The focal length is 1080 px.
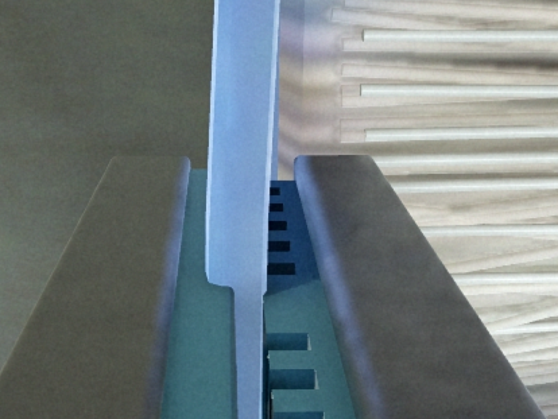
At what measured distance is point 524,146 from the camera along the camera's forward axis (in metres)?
0.090

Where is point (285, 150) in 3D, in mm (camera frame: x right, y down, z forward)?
(1, -5, 90)

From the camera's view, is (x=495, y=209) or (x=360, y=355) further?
(x=495, y=209)

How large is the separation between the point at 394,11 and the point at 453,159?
13mm

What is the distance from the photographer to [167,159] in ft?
0.256

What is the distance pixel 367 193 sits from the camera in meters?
0.070

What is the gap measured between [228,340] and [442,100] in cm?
4.3

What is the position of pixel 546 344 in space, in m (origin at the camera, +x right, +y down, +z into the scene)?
(0.023, 0.012, 0.094)

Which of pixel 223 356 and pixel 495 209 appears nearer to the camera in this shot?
pixel 223 356

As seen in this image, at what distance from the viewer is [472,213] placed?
0.090 m

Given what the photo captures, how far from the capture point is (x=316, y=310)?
2.13 inches

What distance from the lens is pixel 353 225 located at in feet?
0.207

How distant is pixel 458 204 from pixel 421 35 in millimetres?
15

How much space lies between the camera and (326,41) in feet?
0.277

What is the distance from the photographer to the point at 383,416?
4.0 cm

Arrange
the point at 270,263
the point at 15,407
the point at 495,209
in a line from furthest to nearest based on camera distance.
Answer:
1. the point at 495,209
2. the point at 270,263
3. the point at 15,407

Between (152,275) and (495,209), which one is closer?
(152,275)

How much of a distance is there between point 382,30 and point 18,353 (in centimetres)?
4.7

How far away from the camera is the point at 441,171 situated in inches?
3.48

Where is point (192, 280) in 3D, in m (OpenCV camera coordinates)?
(-0.005, 0.004, 0.056)

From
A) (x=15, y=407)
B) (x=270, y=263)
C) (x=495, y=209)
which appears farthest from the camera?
(x=495, y=209)
